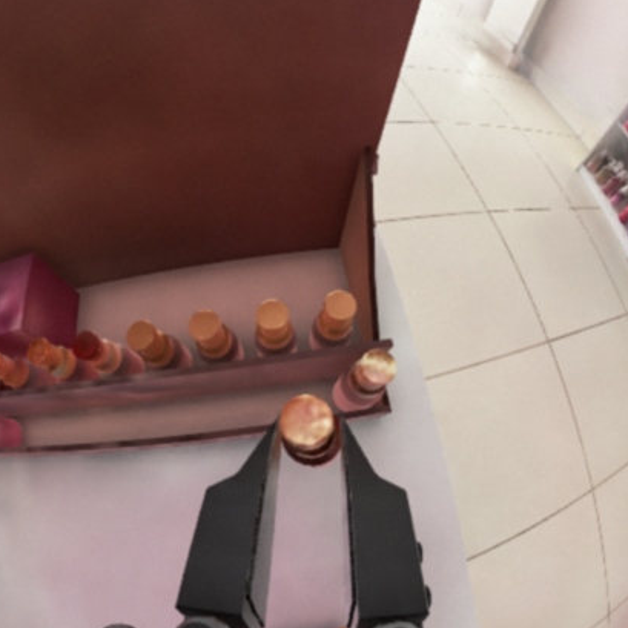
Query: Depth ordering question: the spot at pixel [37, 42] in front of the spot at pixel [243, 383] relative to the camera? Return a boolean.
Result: true
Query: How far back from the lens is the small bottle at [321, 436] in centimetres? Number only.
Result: 8
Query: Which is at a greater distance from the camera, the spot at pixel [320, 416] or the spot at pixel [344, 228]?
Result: spot at pixel [344, 228]
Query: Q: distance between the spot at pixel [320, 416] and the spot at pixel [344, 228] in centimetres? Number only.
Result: 12
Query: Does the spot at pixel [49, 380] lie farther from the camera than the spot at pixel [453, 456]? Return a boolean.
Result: false
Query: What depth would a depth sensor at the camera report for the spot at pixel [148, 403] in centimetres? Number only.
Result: 16
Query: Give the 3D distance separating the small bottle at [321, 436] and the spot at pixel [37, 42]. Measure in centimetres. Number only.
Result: 13
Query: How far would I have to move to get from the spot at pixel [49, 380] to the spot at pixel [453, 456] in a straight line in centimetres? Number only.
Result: 97
